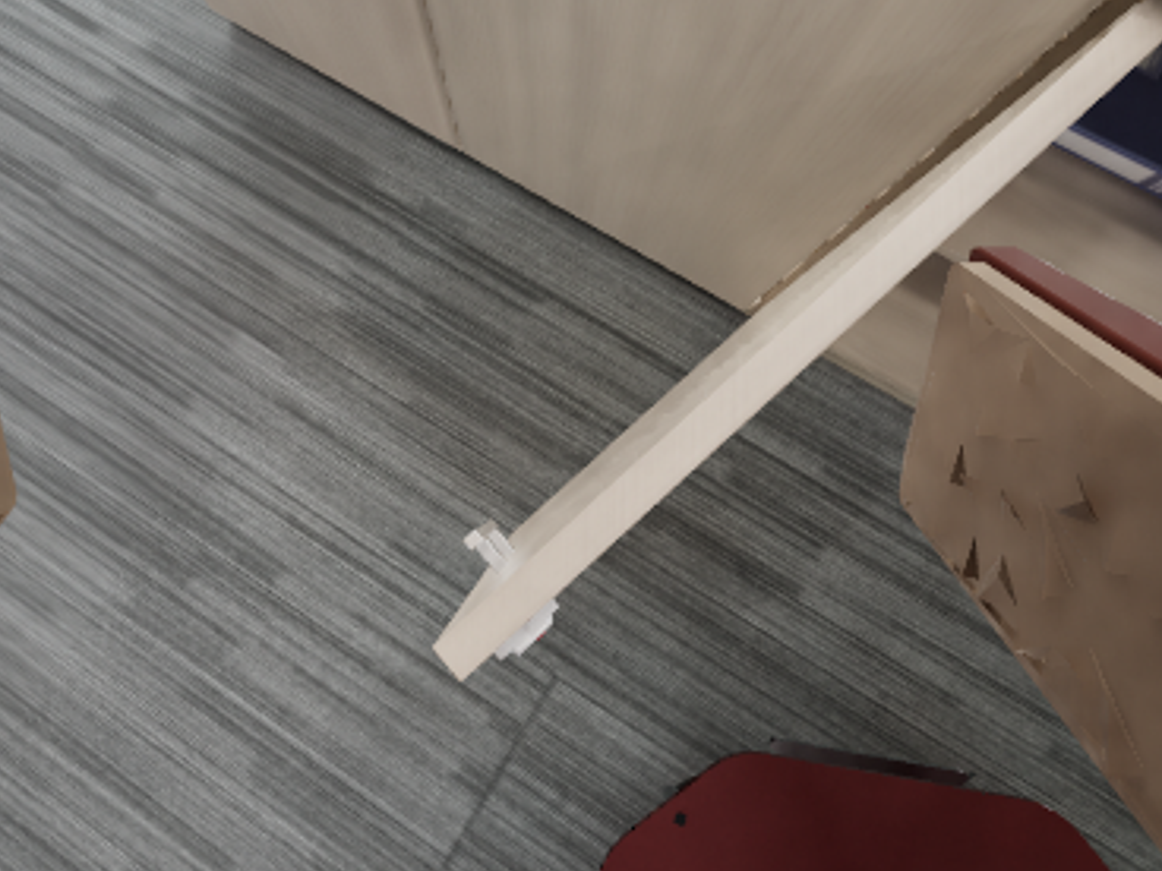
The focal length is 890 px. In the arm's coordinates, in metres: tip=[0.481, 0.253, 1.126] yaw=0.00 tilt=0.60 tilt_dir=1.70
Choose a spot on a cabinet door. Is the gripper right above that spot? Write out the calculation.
Cabinet door: pixel (873, 263)
Where the gripper would land: (542, 475)
Offset right in the picture ≈ 0.147 m
Offset up in the picture ≈ 0.083 m
Picture right, in the arm's axes = (cos(yaw), sin(yaw)) = (cos(0.00), sin(0.00)) = (1.000, 0.000)
Picture up, in the arm's axes = (-sin(yaw), cos(yaw)) = (0.000, 1.000)
Move = offset right · picture right + offset up · picture up = 0.147 · (1.000, 0.000) + 0.083 · (0.000, 1.000) = (0.147, 0.083) m
Goal = tip + move = (0.481, 0.253) + (0.147, 0.083) = (0.628, 0.336) m
Length of the move = √(0.147² + 0.083²) = 0.169 m
Lined up (within 0.02 m)? 0.169 ≥ 0.02, so no
